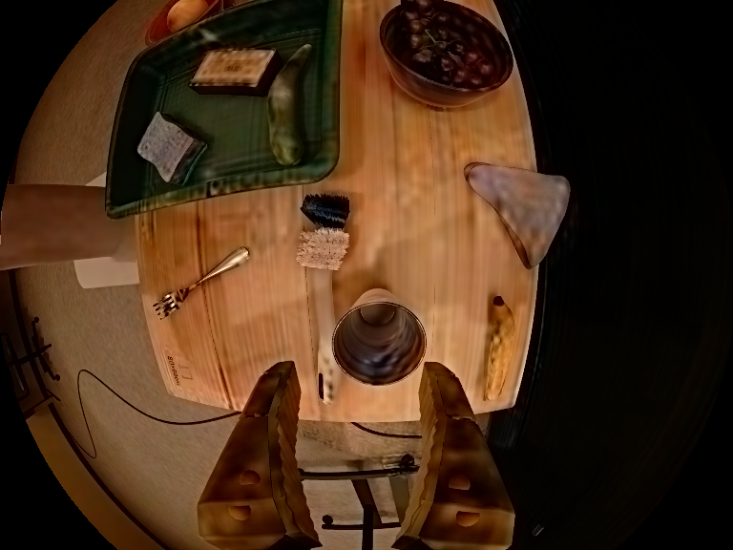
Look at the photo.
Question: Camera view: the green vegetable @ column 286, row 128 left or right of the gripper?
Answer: left

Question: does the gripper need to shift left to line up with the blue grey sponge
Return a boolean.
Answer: true

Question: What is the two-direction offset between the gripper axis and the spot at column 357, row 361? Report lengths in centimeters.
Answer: left by 0.4 cm; down by 5.9 cm

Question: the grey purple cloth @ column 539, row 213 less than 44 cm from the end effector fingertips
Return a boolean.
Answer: true

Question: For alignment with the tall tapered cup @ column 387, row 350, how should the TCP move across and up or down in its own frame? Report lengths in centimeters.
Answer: right by 2.4 cm; down by 6.6 cm

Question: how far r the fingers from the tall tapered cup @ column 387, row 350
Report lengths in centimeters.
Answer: 11.9 cm

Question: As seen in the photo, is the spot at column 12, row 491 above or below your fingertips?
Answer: below

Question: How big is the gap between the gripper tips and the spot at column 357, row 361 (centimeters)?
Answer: 9.5 cm

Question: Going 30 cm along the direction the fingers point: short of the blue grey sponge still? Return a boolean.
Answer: false

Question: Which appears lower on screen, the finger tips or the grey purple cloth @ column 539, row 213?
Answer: the finger tips

